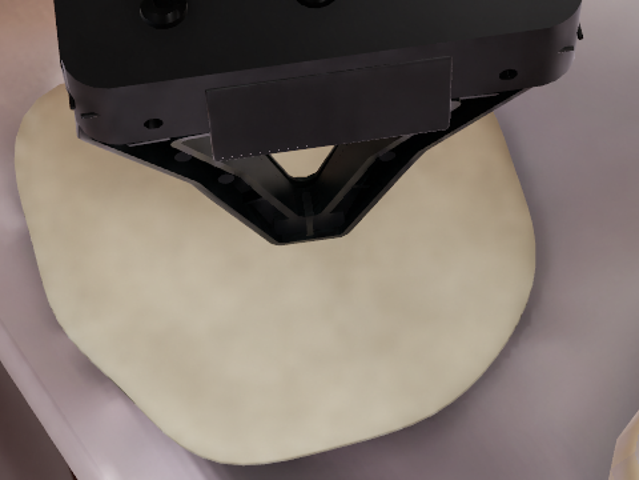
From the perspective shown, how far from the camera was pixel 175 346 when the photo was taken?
43.5 cm

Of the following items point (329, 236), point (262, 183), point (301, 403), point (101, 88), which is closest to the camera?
point (101, 88)

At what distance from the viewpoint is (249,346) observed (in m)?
0.435

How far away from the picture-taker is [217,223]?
44.8 cm

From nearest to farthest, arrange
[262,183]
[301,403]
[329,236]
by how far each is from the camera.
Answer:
1. [262,183]
2. [329,236]
3. [301,403]

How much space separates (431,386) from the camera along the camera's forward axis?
1.402 feet

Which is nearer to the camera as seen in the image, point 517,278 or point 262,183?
point 262,183

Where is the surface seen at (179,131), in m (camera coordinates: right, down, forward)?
(-0.018, -0.014, 0.274)

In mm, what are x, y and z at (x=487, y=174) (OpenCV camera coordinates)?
(35, -14, 452)

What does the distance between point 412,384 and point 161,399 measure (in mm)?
50

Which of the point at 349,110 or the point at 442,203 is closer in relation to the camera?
the point at 349,110

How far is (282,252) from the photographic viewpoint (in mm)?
444

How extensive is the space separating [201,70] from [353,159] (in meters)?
0.083

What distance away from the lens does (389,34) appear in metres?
0.266

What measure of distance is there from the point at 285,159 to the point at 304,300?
0.034m

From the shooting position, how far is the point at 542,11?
26.7cm

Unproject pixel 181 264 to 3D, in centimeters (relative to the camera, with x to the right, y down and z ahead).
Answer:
(-2.8, 0.5, 44.4)

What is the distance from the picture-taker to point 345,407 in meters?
0.425

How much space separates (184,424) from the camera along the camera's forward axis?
427mm

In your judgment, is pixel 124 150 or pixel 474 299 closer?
pixel 124 150

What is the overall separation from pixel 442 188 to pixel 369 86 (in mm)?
181

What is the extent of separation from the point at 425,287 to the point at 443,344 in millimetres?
14
